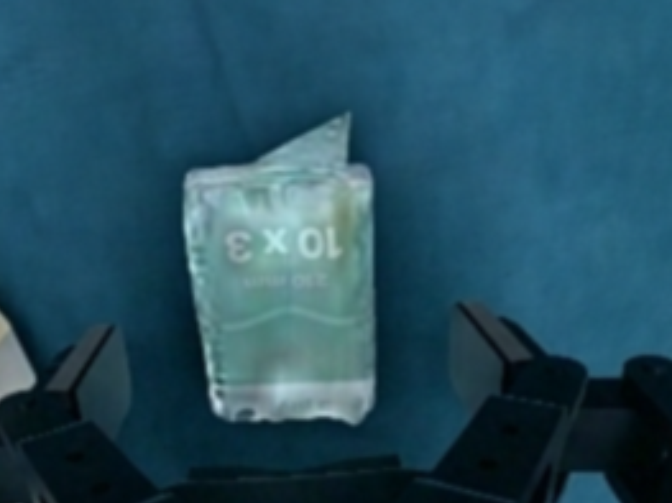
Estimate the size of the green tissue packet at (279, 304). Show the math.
Physical size ≈ 8.0 cm
Edge pixels: (277, 148), (281, 418)
Size in pixels = √((281 - 277)² + (418 - 148)²) = 270 px
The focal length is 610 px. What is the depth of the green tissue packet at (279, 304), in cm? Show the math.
Distance from the camera = focal length × physical size / size in pixels = 610 × 8.0 / 270 = 18.1 cm
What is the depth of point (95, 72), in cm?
17.5
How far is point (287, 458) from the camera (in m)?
0.199
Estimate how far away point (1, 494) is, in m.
0.096
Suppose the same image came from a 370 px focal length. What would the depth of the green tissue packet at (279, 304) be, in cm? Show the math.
Distance from the camera = focal length × physical size / size in pixels = 370 × 8.0 / 270 = 11.0 cm
